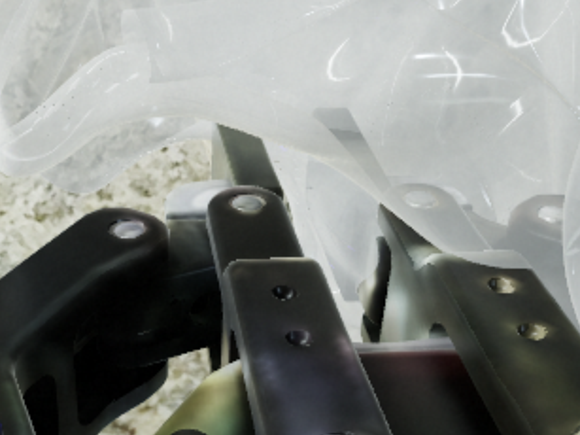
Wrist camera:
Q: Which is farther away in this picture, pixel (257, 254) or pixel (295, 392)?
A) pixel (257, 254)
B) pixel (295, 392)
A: A) pixel (257, 254)
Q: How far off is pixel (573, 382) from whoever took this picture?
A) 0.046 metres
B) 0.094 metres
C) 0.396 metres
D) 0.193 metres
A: B) 0.094 metres
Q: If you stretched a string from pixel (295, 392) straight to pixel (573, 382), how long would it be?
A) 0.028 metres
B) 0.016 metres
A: A) 0.028 metres
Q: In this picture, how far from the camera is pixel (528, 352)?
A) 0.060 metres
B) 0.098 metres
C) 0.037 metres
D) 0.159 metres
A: B) 0.098 metres
